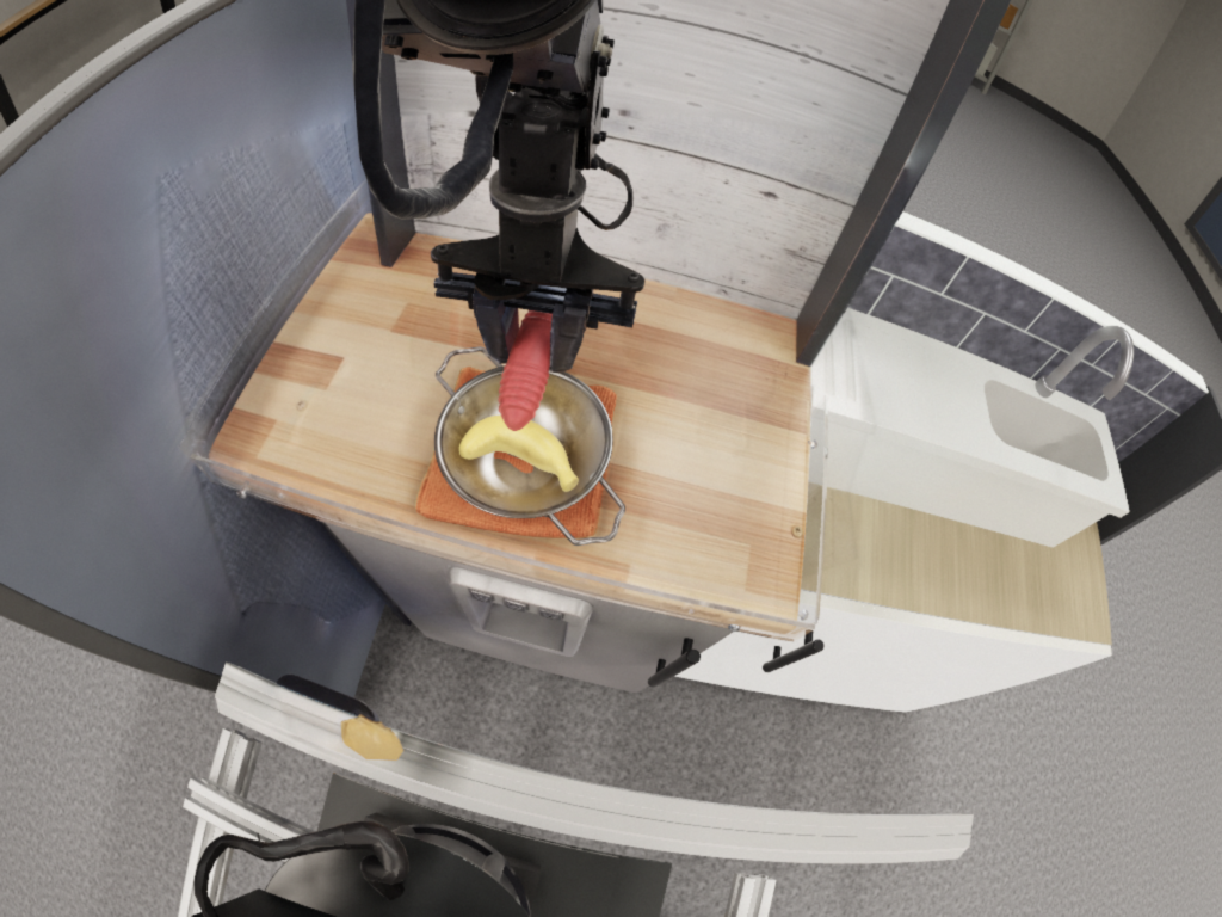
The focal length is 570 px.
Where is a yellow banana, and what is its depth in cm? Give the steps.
Pixel: (489, 438)
Edges: (469, 429), (569, 463)
Size in pixels = sqrt((569 - 469)^2 + (463 - 429)^2) = 106 px
Real size: about 5.9 cm
Distance from the camera = focal length * real size / size in pixels = 570 * 5.9 / 106 = 31.7 cm
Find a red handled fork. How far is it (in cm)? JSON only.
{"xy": [525, 391], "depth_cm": 28.0}
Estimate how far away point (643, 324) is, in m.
0.41
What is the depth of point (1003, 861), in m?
0.71
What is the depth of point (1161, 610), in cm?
101.3
